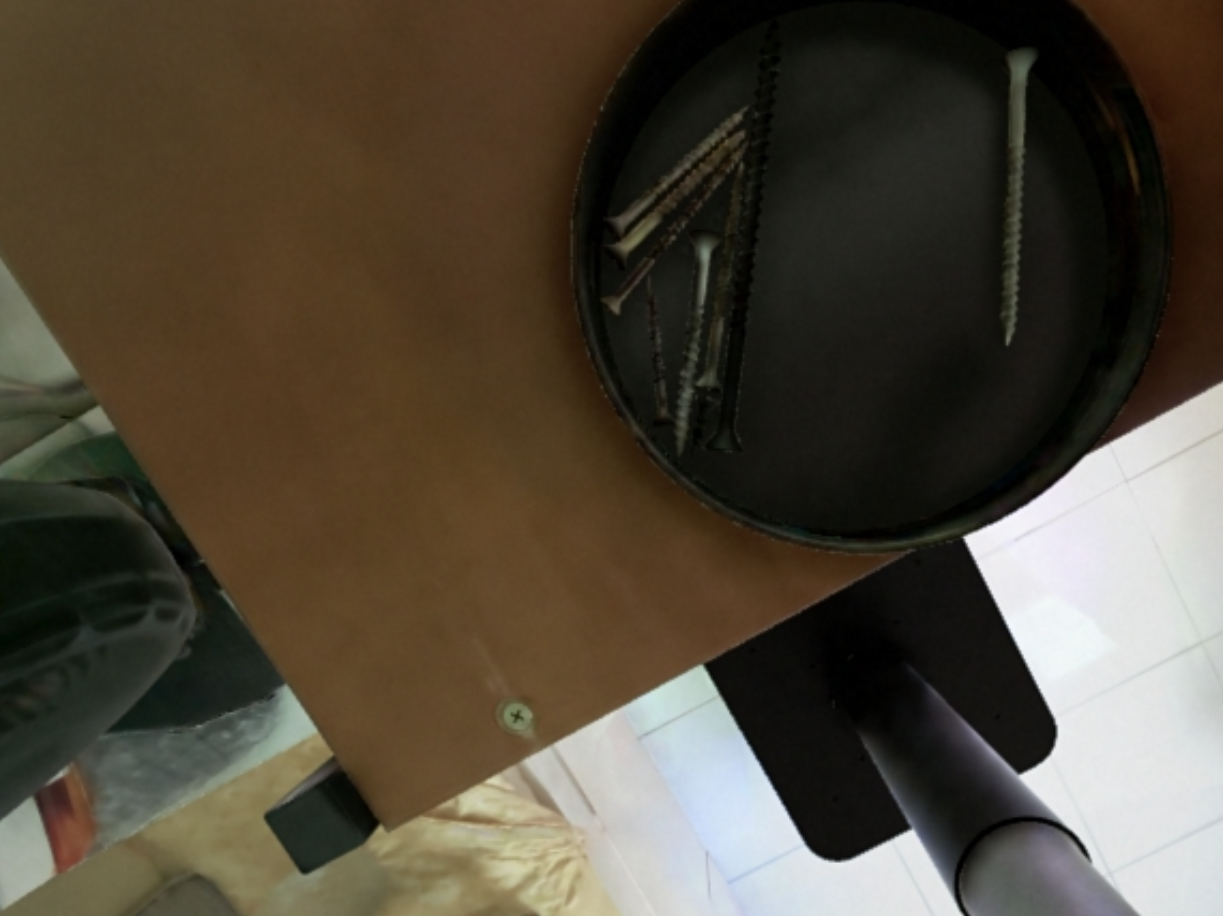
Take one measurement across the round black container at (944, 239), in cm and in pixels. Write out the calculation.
True span ≈ 12.5 cm
Edge pixels: (571, 239), (1173, 239)
Span in pixels = 1173 - 571 = 602 px
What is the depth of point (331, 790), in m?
0.151
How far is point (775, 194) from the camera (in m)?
0.135
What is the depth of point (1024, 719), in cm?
121.2
